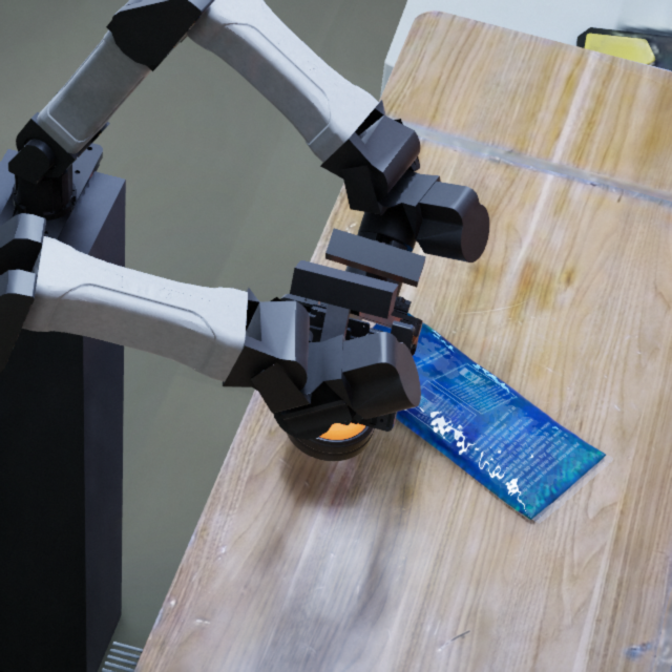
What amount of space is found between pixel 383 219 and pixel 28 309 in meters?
0.470

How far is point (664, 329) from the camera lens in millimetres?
2396

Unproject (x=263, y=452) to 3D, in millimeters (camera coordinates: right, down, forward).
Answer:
(-74, 117, 2242)

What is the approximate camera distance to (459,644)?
6.917 ft

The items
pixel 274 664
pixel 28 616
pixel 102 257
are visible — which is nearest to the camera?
pixel 274 664

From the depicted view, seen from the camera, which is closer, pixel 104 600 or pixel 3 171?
pixel 3 171

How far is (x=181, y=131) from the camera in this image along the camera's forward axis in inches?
149.31

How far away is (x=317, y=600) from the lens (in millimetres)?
2129

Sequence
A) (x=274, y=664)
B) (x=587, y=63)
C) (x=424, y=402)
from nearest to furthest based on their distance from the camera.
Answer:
1. (x=274, y=664)
2. (x=424, y=402)
3. (x=587, y=63)

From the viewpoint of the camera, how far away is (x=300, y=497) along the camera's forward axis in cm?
220.8

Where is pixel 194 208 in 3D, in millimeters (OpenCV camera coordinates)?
(-234, -211, 3675)

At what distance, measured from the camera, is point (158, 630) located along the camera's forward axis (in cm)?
209.2

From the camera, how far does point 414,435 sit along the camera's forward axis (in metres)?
2.272

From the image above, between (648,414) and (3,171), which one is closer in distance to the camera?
(648,414)

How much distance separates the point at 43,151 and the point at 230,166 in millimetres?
1439

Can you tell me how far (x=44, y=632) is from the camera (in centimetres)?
295.6

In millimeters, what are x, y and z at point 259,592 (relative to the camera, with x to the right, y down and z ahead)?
(-73, 246, 2129)

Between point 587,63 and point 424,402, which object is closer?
point 424,402

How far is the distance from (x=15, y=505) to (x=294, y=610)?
0.736 metres

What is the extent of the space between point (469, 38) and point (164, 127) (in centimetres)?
120.1

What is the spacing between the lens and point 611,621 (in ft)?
7.020

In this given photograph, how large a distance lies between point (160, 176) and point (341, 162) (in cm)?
164.2

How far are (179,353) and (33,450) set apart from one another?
855 mm
